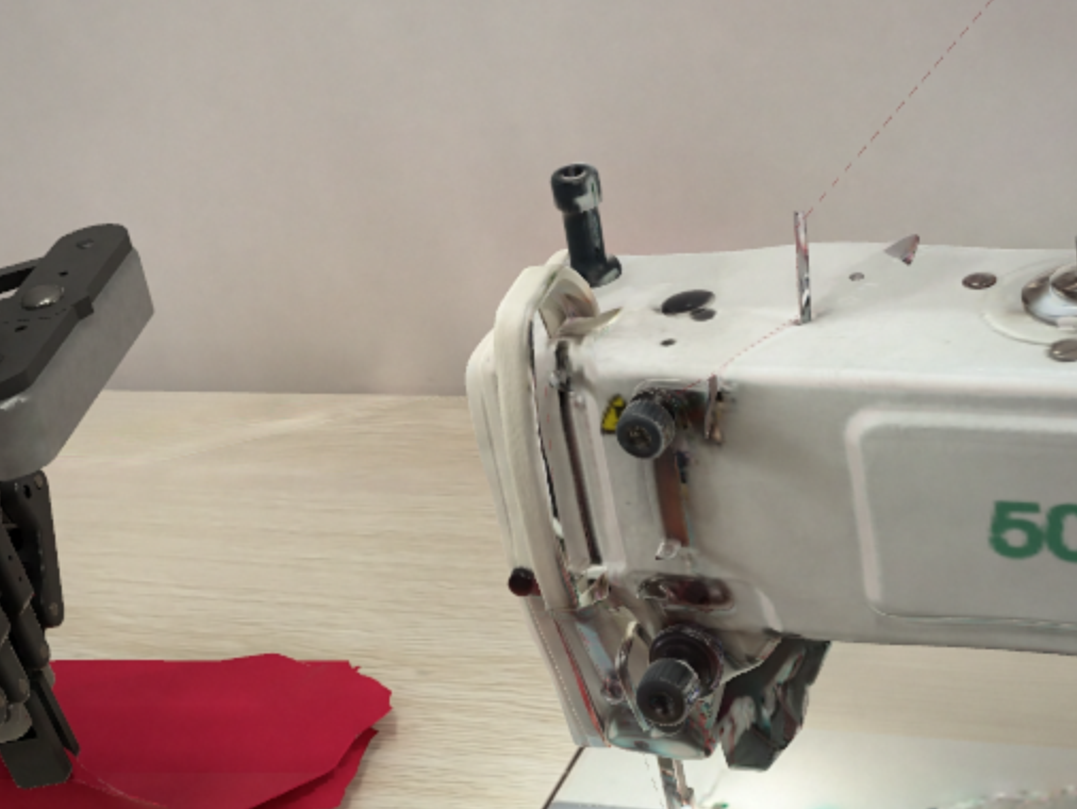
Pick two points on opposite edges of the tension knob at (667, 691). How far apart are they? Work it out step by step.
Physical span ≈ 2.0 cm
Edges: (653, 721), (682, 662)
Apparent span = √((682 − 653)² + (721 − 662)²) = 66 px
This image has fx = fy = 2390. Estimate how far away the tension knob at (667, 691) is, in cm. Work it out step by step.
Depth = focal length × physical span ÷ apparent span = 2390 × 2.0 ÷ 66 = 72.4 cm
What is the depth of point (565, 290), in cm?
70.8
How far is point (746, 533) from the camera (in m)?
0.699
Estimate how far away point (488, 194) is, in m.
1.142
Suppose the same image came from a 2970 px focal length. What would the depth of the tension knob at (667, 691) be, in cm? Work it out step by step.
Depth = focal length × physical span ÷ apparent span = 2970 × 2.0 ÷ 66 = 90.0 cm
